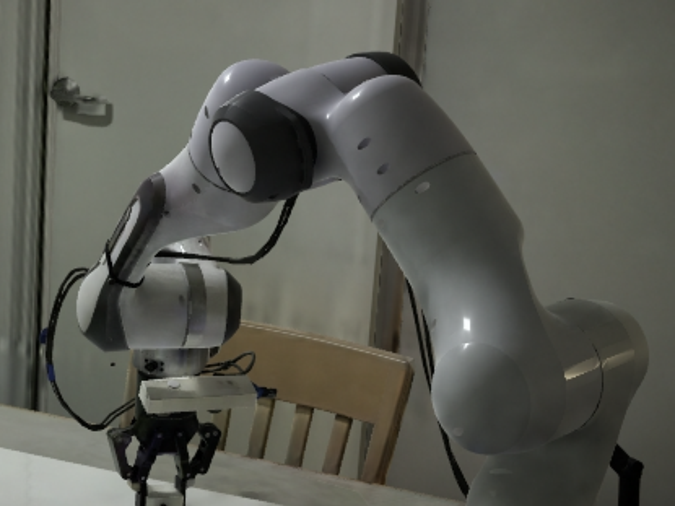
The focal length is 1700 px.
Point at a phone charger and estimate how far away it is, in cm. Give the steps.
Position in the image: (160, 492)
Endpoints: (146, 501), (183, 501)
Span in pixels = 183 - 146 = 37 px
Actual span: about 4.5 cm
Depth = focal length * actual span / span in pixels = 1700 * 4.5 / 37 = 206.8 cm
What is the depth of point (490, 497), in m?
1.463
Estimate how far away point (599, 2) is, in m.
3.474
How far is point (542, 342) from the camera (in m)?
1.382
